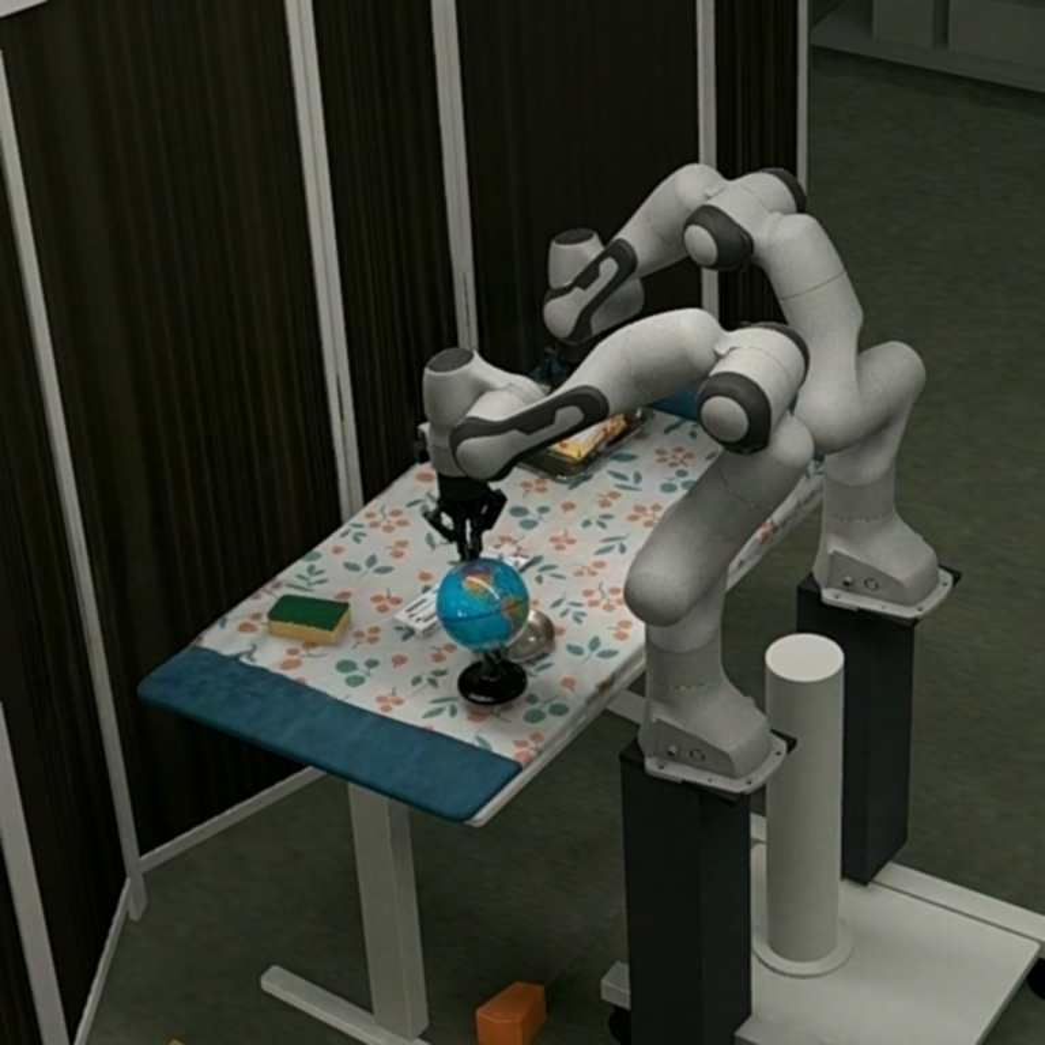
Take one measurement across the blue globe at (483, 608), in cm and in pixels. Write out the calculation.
Physical size ≈ 23.4 cm
Opposite edges: (483, 556), (483, 704)
Apparent size = 704 - 556 = 148 px
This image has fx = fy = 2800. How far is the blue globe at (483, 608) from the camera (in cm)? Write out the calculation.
Depth = focal length * physical size / apparent size = 2800 * 23.4 / 148 = 442.7 cm
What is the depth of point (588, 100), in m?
5.18
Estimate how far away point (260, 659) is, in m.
4.40
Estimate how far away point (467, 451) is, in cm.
389.0
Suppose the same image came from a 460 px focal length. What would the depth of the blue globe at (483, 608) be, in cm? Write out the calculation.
Depth = focal length * physical size / apparent size = 460 * 23.4 / 148 = 72.7 cm
